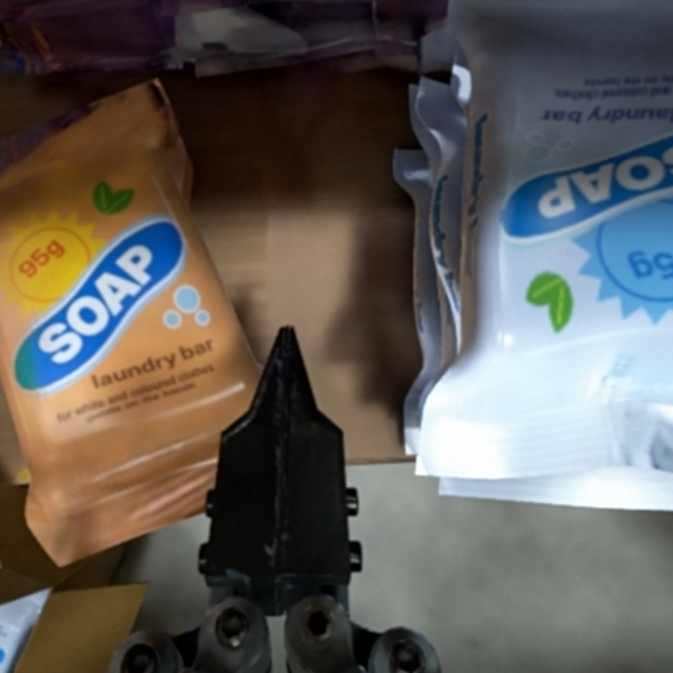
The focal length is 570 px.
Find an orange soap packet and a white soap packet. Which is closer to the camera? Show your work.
Orange soap packet: pixel (116, 464), depth ≈ 17.2 cm
White soap packet: pixel (669, 253), depth ≈ 13.3 cm
Depths: 13.3 < 17.2
Closer: white soap packet
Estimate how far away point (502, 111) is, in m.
0.147
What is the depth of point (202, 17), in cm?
23.8
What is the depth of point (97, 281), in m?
0.181
